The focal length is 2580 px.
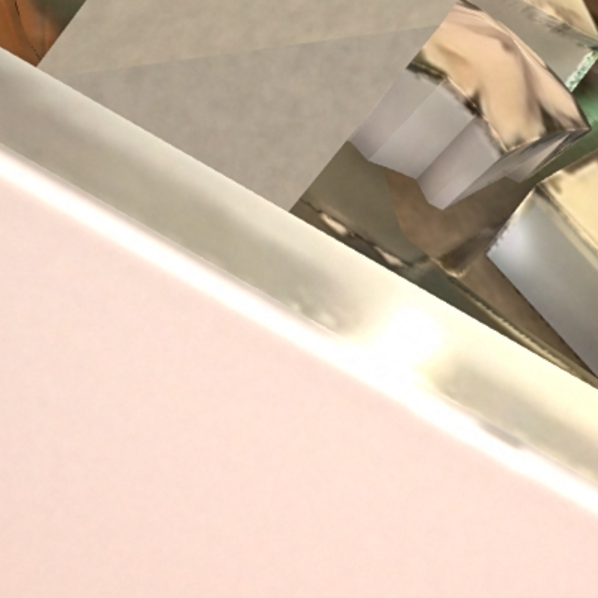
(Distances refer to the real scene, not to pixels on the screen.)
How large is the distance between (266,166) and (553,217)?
6.84 inches

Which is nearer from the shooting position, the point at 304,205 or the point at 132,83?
the point at 132,83

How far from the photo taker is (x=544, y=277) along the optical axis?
0.57 m

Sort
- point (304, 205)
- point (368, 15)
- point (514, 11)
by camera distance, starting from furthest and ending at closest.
point (514, 11) > point (304, 205) > point (368, 15)

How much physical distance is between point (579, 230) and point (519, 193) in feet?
0.14

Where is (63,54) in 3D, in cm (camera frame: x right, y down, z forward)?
(-3.6, -3.7, 39.3)

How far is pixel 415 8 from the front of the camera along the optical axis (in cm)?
39.3

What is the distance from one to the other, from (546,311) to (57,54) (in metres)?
0.20

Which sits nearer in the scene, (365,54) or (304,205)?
(365,54)

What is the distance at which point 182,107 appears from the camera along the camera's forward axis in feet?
1.29

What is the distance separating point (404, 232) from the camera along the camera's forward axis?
0.57 m

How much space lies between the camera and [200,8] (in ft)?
1.29

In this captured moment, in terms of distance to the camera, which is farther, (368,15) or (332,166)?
(332,166)

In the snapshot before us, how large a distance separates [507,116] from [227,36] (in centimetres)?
17.9

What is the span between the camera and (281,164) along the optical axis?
15.72 inches

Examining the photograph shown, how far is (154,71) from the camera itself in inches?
15.44

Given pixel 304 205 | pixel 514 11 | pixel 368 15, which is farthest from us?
pixel 514 11

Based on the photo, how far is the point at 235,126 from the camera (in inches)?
15.61

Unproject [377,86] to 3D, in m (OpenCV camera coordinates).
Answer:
(0.012, -0.033, 0.395)

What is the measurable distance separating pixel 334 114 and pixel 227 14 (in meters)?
0.02

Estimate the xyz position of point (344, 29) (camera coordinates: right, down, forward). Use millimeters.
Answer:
(7, -41, 392)

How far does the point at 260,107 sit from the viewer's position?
39.5cm
